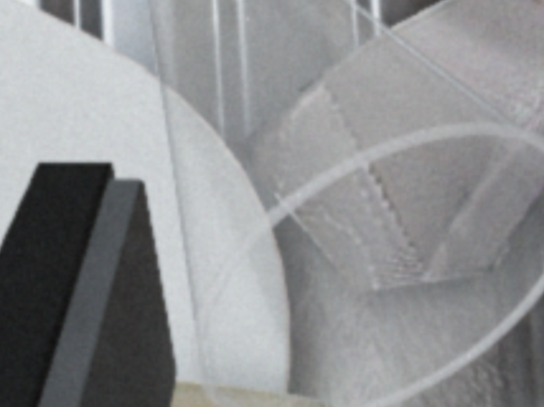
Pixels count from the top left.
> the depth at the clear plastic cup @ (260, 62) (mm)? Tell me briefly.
Depth: 202 millimetres.
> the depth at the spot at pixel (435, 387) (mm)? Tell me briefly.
Depth: 264 millimetres.
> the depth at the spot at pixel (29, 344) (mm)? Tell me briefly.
Depth: 87 millimetres.
